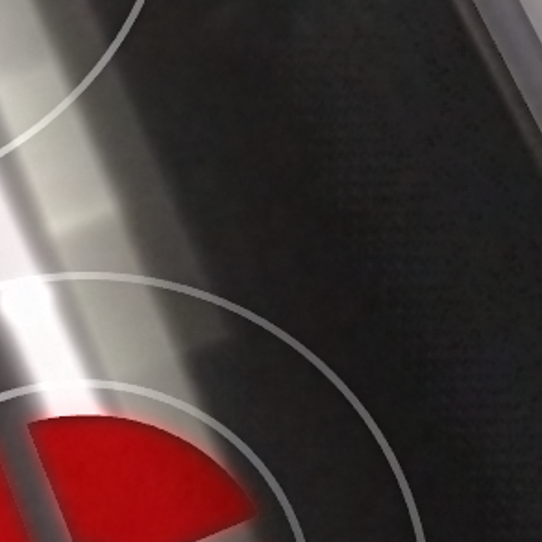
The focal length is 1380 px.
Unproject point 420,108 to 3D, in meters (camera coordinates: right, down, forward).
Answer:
(0.022, -0.023, 0.201)

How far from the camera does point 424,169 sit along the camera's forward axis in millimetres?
197

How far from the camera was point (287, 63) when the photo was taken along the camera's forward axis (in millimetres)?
202

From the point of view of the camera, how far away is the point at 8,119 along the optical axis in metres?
0.196

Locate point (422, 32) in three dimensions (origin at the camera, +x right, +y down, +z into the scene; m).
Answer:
(0.022, -0.035, 0.205)

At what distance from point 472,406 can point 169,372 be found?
0.041 metres

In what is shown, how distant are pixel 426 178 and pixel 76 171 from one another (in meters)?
0.049

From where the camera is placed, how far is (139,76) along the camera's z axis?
200 mm

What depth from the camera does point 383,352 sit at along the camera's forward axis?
18.8cm

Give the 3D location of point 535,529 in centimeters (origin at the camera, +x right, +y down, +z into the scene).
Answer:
(3.5, 3.4, 18.1)

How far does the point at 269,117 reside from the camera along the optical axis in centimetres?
19.9

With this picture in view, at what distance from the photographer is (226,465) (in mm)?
182

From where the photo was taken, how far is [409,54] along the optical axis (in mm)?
203

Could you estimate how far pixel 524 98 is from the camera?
7.95 inches

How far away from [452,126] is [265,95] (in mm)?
27
